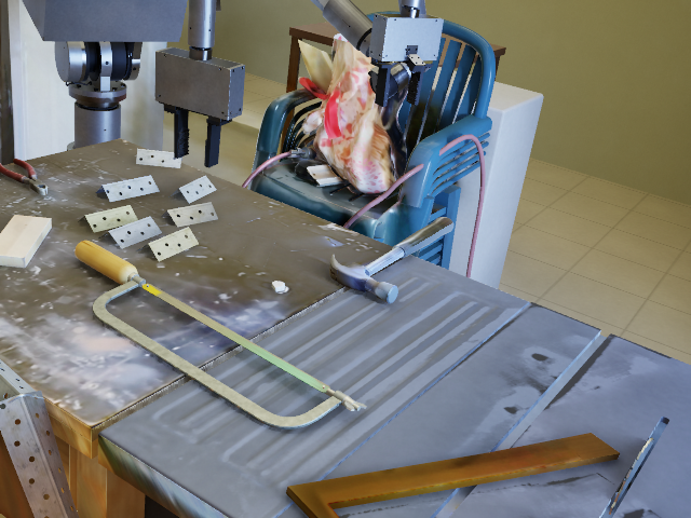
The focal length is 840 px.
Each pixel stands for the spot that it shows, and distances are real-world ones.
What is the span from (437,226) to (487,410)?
0.483 meters

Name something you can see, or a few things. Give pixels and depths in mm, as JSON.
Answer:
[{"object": "perforated metal angle strip", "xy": [53, 482], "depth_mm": 838}]

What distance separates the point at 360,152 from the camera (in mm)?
2266

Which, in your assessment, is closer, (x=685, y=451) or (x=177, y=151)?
(x=685, y=451)

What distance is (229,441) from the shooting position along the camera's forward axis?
2.814ft

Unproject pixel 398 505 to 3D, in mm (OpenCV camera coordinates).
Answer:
(51, 237, 806)

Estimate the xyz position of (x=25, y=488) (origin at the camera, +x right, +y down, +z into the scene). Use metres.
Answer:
(-0.319, 0.229, 0.836)

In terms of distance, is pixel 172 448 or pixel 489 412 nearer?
pixel 172 448

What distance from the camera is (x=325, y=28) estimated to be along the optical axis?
3227mm

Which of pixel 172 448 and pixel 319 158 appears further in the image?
pixel 319 158

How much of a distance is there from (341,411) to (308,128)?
1532mm

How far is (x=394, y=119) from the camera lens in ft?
7.816

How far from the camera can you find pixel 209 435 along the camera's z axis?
0.864 metres

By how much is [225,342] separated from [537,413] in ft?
1.260

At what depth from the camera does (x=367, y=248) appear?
4.361 feet

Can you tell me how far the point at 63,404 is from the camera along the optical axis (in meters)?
0.877

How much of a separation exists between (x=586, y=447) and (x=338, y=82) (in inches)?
62.74

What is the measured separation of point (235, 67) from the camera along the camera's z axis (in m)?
1.312
